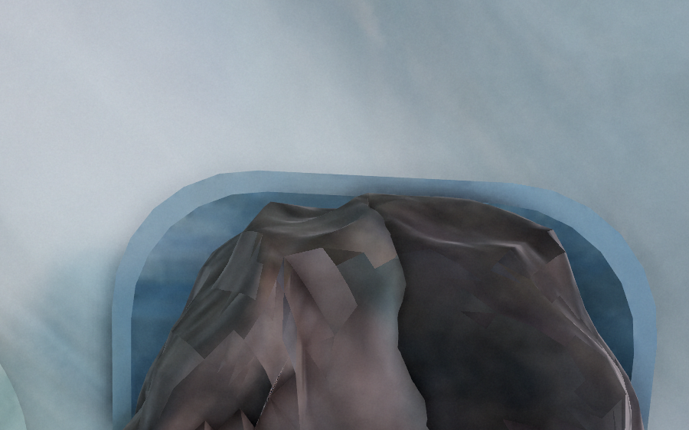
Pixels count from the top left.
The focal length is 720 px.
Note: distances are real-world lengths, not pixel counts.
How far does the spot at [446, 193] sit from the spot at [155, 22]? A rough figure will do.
3 in

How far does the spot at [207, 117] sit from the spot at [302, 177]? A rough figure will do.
2 in

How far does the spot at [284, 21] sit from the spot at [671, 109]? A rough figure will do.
4 in

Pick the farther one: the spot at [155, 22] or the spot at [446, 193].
the spot at [155, 22]

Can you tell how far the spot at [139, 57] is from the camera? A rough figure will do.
6 in

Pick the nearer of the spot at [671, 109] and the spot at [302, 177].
the spot at [302, 177]

